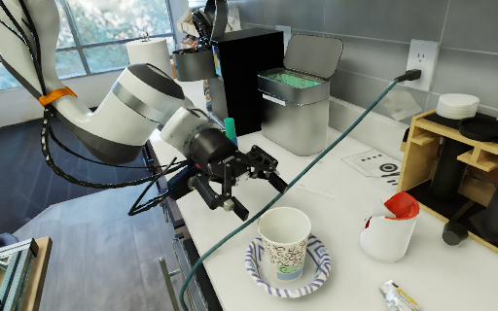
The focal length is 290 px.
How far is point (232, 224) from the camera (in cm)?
65.7
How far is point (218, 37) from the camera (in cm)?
95.1
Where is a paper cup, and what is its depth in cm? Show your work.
Position in the image: (281, 223)
Opposite edges: (284, 207), (284, 283)
Apparent size = 283 - 207 = 76 px
Real size ≈ 13.0 cm
Distance from the camera = focal length * real size / apparent size = 290 * 13.0 / 76 = 49.6 cm
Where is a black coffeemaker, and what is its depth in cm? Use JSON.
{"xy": [237, 100], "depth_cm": 98.5}
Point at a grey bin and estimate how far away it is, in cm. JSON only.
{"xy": [295, 94], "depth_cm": 80.2}
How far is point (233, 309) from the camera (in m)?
0.480
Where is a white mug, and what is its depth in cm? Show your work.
Position in the image: (397, 233)
Opposite edges: (376, 259), (400, 191)
Apparent size = sqrt((400 - 376)^2 + (259 - 191)^2) = 72 px
Real size ≈ 13.1 cm
Distance from the camera = focal length * real size / apparent size = 290 * 13.1 / 72 = 52.8 cm
